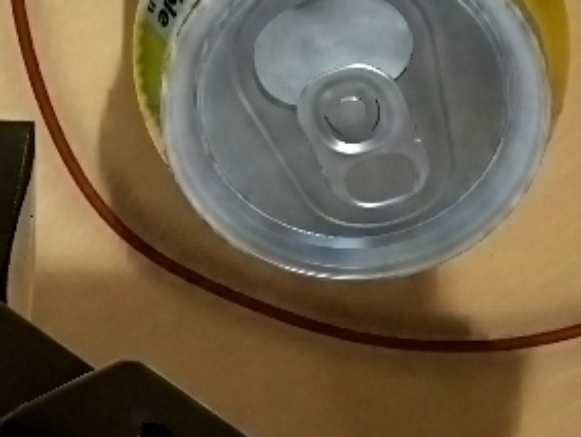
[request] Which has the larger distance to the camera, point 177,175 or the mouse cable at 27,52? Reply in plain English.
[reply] Between point 177,175 and the mouse cable at 27,52, the one lying at greater depth is the mouse cable at 27,52.
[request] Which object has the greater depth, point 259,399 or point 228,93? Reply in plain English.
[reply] Of point 259,399 and point 228,93, the one farther from the camera is point 259,399.
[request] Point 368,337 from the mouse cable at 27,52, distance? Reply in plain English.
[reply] Between point 368,337 and the mouse cable at 27,52, the distance is 11.0 centimeters.
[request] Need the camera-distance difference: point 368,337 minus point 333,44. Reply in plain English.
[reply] The extra depth of point 368,337 over point 333,44 is 14.9 centimeters.
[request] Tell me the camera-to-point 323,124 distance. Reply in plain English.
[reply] Relative to the camera, point 323,124 sits at a depth of 19.1 centimeters.
